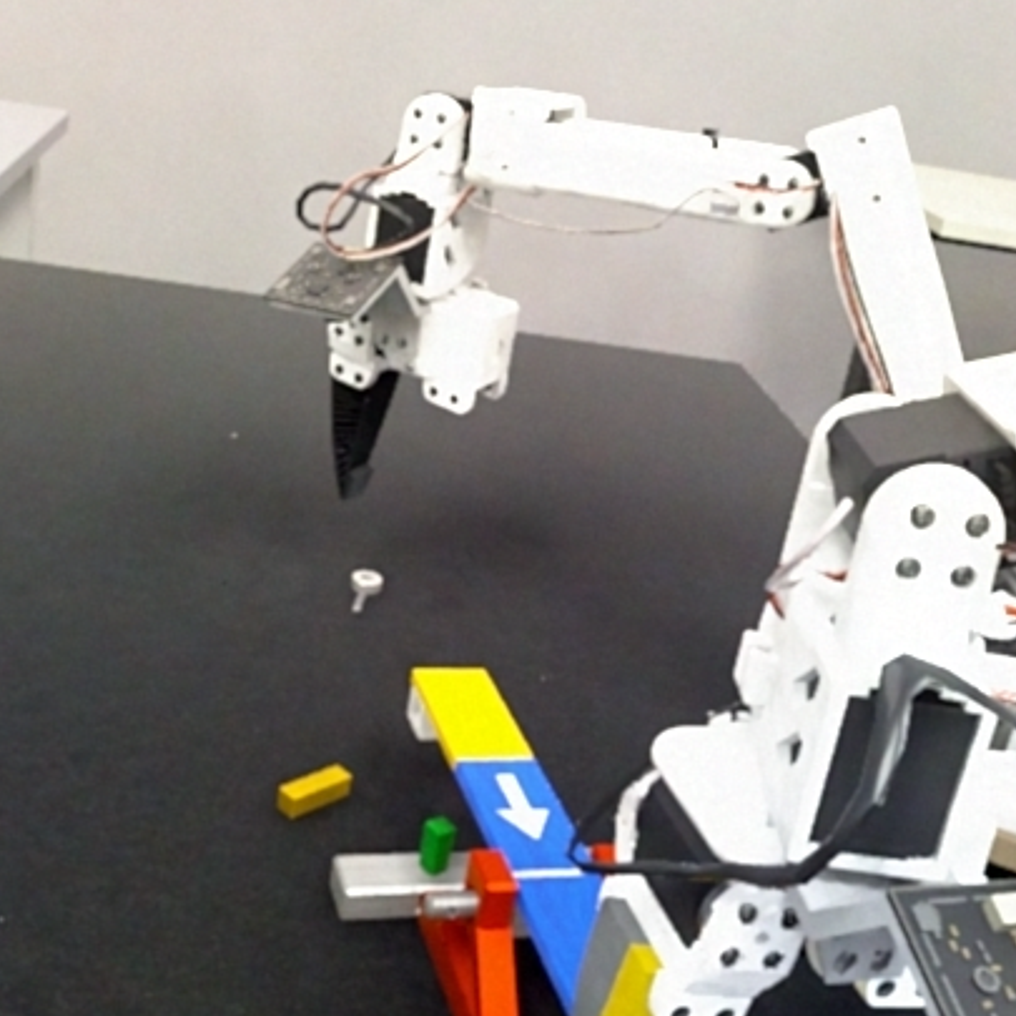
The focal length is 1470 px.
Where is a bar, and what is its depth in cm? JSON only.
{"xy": [375, 899], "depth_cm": 44.7}
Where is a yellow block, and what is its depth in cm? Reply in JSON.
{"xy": [312, 799], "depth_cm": 49.5}
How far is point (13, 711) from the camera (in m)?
0.524
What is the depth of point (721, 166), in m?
0.518
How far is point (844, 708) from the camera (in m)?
0.260
